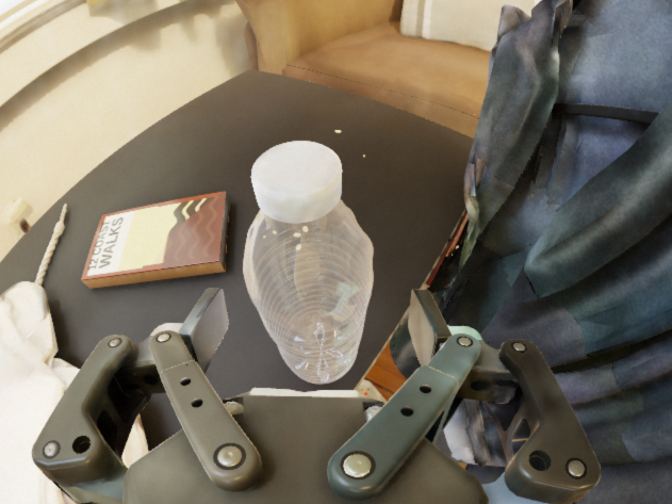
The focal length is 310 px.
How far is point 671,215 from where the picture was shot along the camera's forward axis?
3.58 inches

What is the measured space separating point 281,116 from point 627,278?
501 millimetres

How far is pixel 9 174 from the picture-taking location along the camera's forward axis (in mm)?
467

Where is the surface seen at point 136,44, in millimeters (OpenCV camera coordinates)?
(-581, -606, 631)

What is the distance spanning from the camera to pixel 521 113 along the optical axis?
0.200 m

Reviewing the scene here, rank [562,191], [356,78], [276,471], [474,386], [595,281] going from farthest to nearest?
[356,78], [562,191], [595,281], [474,386], [276,471]

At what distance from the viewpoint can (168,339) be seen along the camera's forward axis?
3.59 inches

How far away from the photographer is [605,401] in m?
0.159

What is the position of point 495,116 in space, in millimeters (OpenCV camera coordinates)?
(136, -115, 223)

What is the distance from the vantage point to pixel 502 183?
261 mm

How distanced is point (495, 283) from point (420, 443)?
0.349m

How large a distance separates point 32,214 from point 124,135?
0.376m

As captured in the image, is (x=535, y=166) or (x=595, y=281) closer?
(x=595, y=281)

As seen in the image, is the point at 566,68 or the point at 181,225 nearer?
the point at 566,68

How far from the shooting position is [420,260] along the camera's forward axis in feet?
1.029

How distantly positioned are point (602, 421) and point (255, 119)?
1.928 feet

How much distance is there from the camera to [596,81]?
15.3 centimetres

